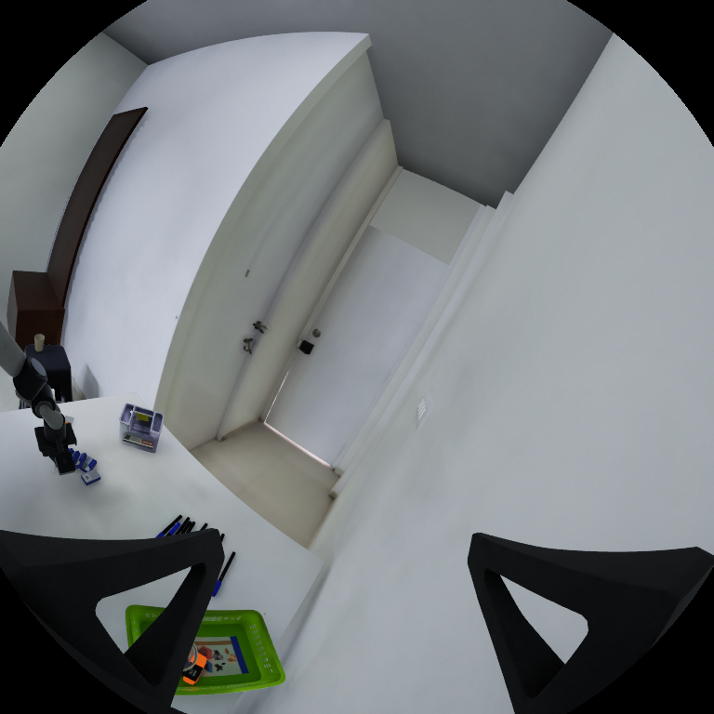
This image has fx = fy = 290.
Estimate depth: the gray organizer at <143, 428>. Tell me briefly. Answer: It's roughly 69.7 cm from the lens.
Where along the depth axis is the point at <140, 408>, counting from the camera? Tell me briefly. Answer: Around 69.6 cm.
Which one is less deep in the scene, the point at <67, 441> or the point at <447, 87>? Tell me briefly. Answer: The point at <67, 441>.
is the point at <388, 73> closer than 300 cm to the camera Answer: yes
Between the point at <82, 454> and the point at <231, 644>, which is further from where the shot was taken? Tell me briefly. Answer: The point at <82, 454> sits farther back.
In this picture, how far from the camera is the point at <452, 95>? Tell me briefly. Answer: I'd estimate 104.6 cm.
How much is the distance from the gray organizer at <143, 428> to the point at <140, 408>? Tell me briefly. Answer: Approximately 6.2 cm.
